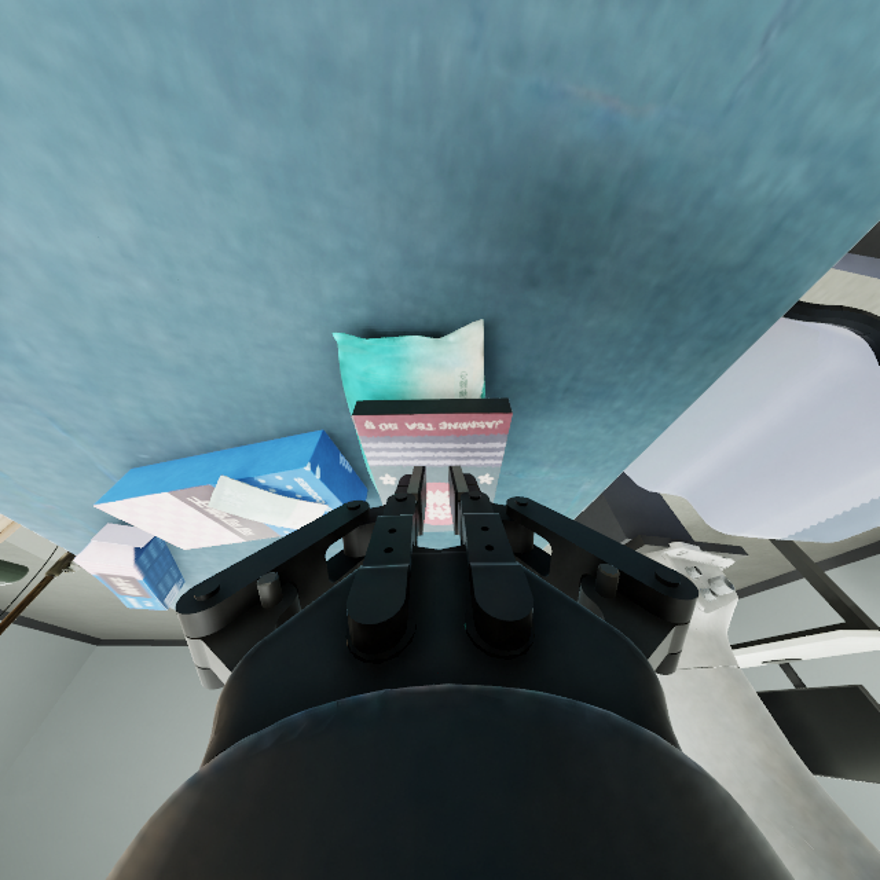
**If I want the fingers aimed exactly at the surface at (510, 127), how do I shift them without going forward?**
33 millimetres right, 168 millimetres up.

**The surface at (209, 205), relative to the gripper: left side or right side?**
Left.

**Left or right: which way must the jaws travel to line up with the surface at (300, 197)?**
Left.

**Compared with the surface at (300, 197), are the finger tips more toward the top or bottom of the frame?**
Bottom.

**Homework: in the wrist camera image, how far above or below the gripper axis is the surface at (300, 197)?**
147 millimetres up.

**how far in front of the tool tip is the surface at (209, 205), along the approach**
25 millimetres.

